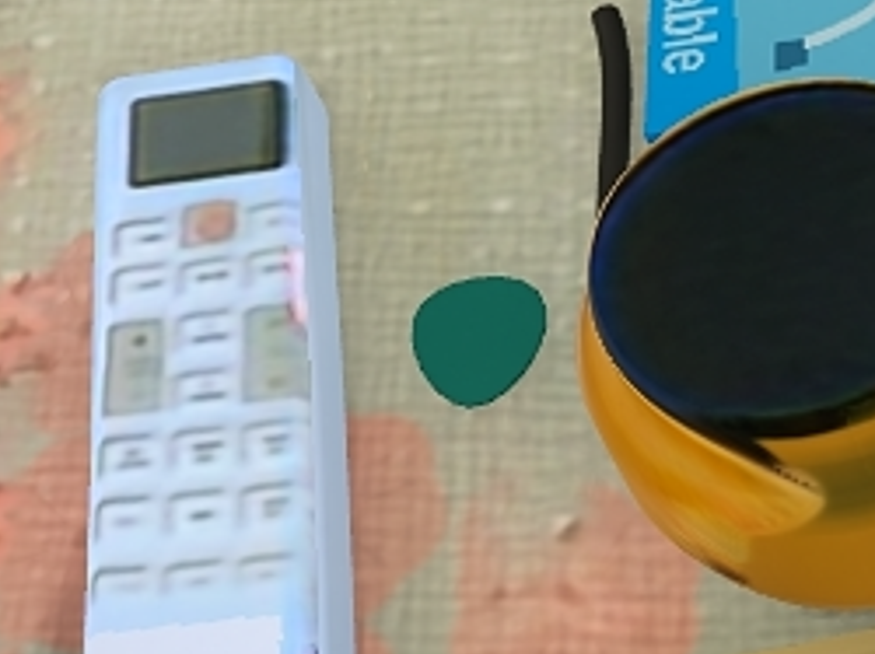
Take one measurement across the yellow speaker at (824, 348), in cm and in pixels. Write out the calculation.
Real size ≈ 8.6 cm
Edge pixels: (810, 607), (839, 77)
Apparent size = √((839 − 810)² + (607 − 77)²) = 531 px
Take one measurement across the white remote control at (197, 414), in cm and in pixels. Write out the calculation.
Real size ≈ 4.5 cm
Edge pixels: (91, 414), (345, 414)
Apparent size = 345 − 91 = 254 px
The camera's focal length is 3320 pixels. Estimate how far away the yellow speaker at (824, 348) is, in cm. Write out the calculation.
Distance from the camera = focal length × real size ÷ apparent size = 3320 × 8.6 ÷ 531 = 53.8 cm
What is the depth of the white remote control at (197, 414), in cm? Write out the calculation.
Distance from the camera = focal length × real size ÷ apparent size = 3320 × 4.5 ÷ 254 = 58.8 cm
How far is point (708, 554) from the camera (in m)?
0.539
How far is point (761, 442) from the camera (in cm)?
51.0
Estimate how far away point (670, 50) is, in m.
0.607
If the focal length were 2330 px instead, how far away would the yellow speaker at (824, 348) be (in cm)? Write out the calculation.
Distance from the camera = focal length × real size ÷ apparent size = 2330 × 8.6 ÷ 531 = 37.7 cm
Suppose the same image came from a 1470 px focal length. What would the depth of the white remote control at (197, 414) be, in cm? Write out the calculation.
Distance from the camera = focal length × real size ÷ apparent size = 1470 × 4.5 ÷ 254 = 26.0 cm
